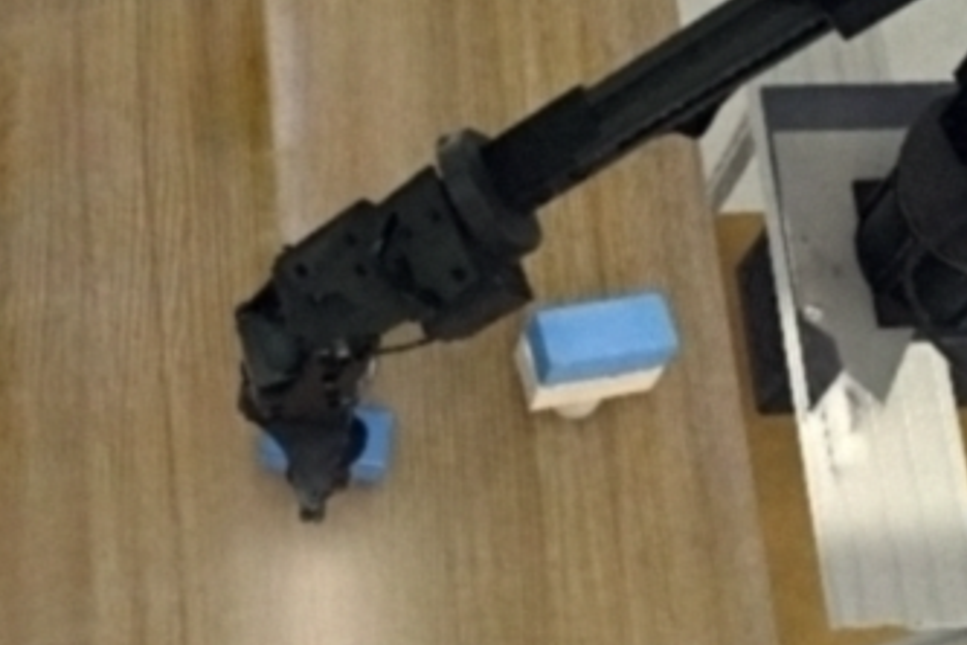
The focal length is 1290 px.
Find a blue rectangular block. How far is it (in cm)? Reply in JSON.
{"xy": [631, 341], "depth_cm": 57.4}
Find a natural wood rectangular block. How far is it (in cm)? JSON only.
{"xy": [547, 399], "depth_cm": 61.2}
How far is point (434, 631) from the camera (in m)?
0.621
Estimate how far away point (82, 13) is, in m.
0.714
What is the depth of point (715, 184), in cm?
121.3
